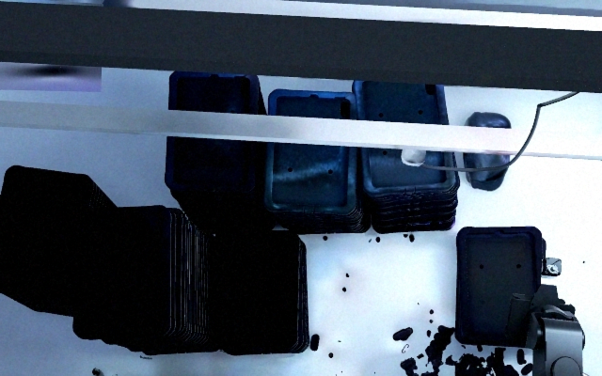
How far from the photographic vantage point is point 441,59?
1261 millimetres

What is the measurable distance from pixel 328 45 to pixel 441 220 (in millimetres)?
807

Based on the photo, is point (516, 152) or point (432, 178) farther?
point (432, 178)

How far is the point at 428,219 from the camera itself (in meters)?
2.013

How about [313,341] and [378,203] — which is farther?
[313,341]

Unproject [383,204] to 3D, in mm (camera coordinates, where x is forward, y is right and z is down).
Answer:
(1895, 137, 27)

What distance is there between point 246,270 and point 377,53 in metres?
0.775

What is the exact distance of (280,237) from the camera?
6.483ft

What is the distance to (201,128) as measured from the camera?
170.5 centimetres

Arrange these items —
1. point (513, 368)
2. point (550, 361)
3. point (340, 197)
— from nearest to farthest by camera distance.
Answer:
point (550, 361) < point (340, 197) < point (513, 368)

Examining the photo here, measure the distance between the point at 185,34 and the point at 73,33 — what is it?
0.415 feet

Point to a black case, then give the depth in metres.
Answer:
(256, 288), 1.952 metres

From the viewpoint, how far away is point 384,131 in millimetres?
1697

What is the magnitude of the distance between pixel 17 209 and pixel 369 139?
59.6cm

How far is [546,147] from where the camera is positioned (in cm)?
168.3

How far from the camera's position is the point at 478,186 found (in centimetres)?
210.6

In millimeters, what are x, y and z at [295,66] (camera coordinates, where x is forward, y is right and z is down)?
(1266, -6, -135)

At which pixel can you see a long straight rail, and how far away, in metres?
(493, 137), 1.689 metres

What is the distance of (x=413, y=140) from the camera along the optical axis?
1691 millimetres
